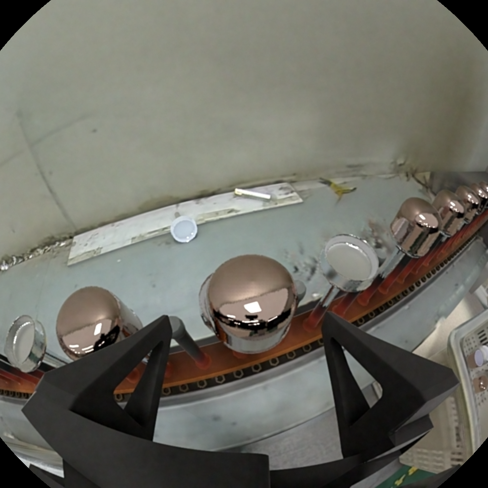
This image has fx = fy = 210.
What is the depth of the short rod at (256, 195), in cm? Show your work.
Real size ≈ 9.1 cm
Edges: (234, 191), (271, 198)
Size in pixels = √((271 − 234)² + (198 − 191)²) = 38 px
Depth = focal length × real size / size in pixels = 210 × 9.1 / 38 = 50.3 cm
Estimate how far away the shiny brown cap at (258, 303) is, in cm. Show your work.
Real size ≈ 4.8 cm
Edges: (205, 303), (297, 303)
Size in pixels = 297 − 205 = 92 px
Depth = focal length × real size / size in pixels = 210 × 4.8 / 92 = 11.0 cm
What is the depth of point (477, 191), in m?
0.227
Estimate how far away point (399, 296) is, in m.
0.313
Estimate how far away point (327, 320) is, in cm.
10.4
